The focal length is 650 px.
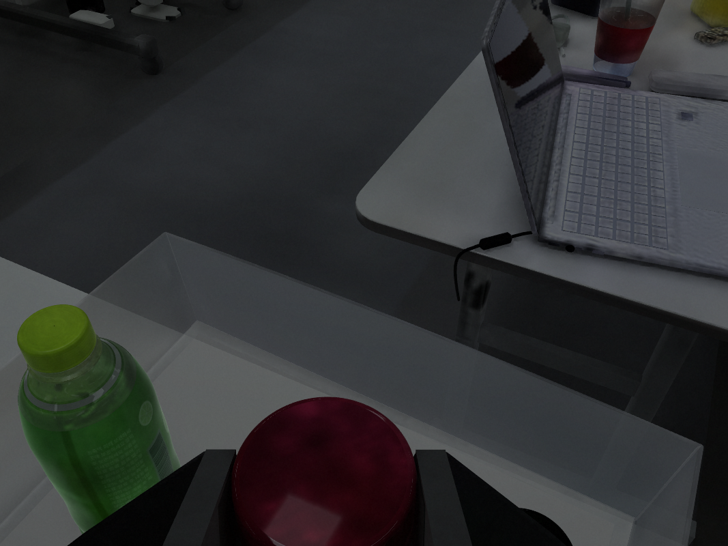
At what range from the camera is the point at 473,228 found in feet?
2.421

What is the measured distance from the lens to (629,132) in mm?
860

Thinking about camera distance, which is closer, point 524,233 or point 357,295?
point 524,233

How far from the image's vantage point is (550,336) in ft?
4.983

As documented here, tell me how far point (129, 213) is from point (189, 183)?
0.204 m

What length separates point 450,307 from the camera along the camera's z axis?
62.32 inches

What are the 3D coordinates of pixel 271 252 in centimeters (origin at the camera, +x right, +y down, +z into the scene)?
(-24.5, -5.5, 172.4)

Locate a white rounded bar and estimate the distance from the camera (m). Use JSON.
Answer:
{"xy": [659, 81], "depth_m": 0.952}

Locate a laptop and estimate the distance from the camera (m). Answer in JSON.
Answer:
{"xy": [673, 160], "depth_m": 0.815}

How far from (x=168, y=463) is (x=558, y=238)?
497mm

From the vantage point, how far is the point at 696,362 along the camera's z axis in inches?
57.68

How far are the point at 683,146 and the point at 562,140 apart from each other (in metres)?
0.152

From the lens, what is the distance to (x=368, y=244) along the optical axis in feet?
5.735

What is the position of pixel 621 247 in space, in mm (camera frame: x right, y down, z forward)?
(272, -27, 696)

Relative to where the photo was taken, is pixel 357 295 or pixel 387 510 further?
pixel 357 295

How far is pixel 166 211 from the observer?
184.8 centimetres

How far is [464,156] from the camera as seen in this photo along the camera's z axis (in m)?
0.843

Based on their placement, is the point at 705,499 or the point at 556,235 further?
the point at 705,499

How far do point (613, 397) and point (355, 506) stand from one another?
140.1cm
